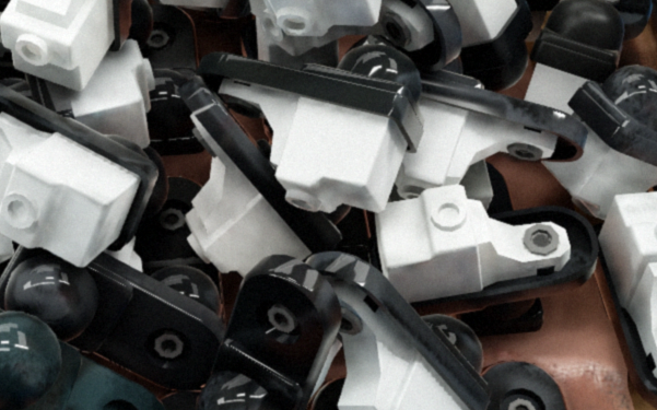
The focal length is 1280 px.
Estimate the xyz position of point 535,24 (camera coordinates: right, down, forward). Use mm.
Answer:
(59, -51, 364)

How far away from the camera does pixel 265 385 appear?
0.277m

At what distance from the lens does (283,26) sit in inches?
10.92

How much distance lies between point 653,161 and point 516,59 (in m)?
0.043

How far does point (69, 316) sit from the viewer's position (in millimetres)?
277

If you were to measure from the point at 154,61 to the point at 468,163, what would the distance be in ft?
0.336

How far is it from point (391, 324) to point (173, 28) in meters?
0.130

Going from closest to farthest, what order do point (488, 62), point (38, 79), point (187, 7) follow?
point (38, 79) < point (488, 62) < point (187, 7)

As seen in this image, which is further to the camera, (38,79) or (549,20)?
(549,20)

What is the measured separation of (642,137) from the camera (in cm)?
31.3

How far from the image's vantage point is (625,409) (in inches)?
12.12

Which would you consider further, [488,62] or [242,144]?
[488,62]

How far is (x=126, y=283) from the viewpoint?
286mm

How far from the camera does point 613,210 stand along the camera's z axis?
32.0cm

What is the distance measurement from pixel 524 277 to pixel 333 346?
50mm

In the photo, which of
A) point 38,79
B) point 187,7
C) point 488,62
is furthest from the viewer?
point 187,7

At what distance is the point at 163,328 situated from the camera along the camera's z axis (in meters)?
0.295

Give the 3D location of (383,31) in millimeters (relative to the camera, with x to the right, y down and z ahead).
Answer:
(13, -40, 298)

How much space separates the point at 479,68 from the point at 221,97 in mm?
68

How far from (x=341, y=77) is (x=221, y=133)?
2.9cm

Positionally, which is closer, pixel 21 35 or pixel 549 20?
pixel 21 35

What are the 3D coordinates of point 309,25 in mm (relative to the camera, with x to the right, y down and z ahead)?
(-4, -38, 275)

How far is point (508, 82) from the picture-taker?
33.3 centimetres
